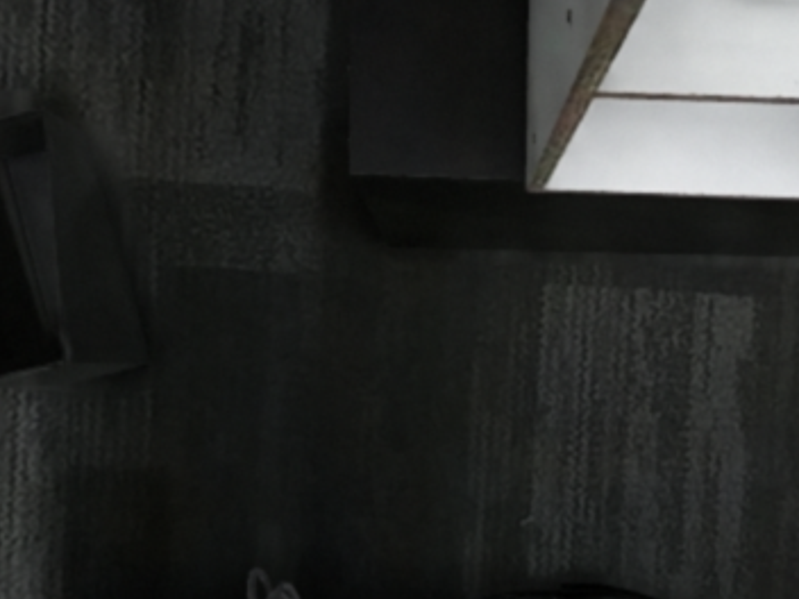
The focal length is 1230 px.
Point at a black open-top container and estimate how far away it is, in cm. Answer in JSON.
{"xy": [32, 239], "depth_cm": 131.0}
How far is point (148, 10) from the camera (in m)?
1.316
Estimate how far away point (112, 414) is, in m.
1.327
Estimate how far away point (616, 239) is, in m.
1.226
